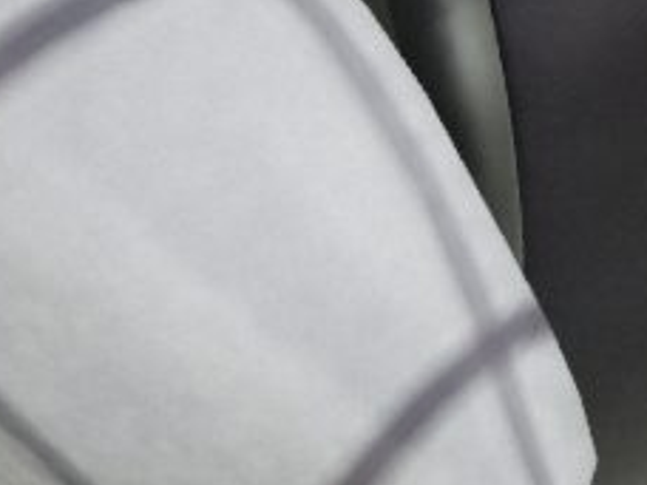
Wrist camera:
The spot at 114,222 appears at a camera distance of 15.2 centimeters.
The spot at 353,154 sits 15.1 centimeters from the camera.
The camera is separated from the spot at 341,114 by 15.1 centimeters.
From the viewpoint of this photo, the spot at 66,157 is 15.2 centimeters away.
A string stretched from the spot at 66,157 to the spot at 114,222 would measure 0.6 centimeters.
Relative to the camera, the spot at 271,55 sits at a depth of 15.1 centimeters.
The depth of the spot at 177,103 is 15.1 centimeters.
